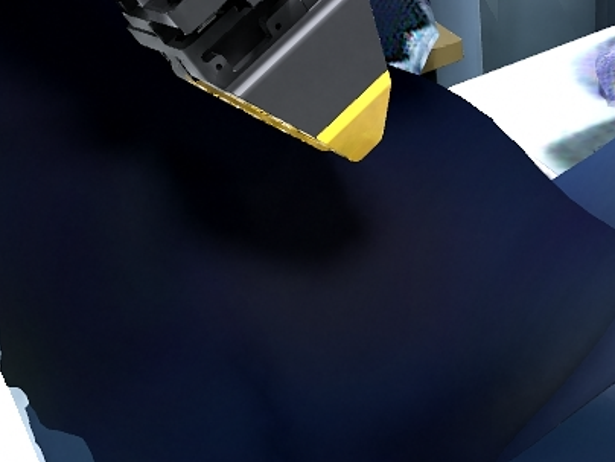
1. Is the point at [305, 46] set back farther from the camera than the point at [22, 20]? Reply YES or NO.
NO
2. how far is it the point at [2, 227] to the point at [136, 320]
Approximately 6.8 cm.
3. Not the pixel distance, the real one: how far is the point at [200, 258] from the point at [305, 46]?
Close to 12.0 cm.
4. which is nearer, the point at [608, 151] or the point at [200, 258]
It's the point at [200, 258].
